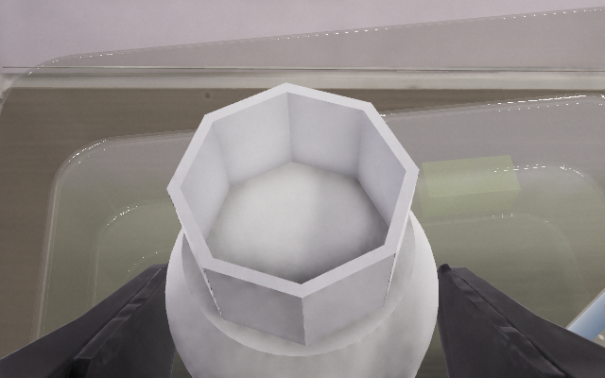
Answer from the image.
How far into the scene is the point at x=247, y=159, counting from the camera?
8.8 centimeters

camera to the white bottle at x=330, y=229 distance pls
8.8 centimeters

The point at x=318, y=220 or the point at x=385, y=257, farther from camera?
the point at x=318, y=220

For my depth test, please say which of the point at x=382, y=264 and the point at x=250, y=177 is the farther object.
the point at x=250, y=177

Compute the depth of the point at x=425, y=308 in camera coordinates.
9.0 centimeters

Estimate depth: the point at x=347, y=123.
8.2 centimeters

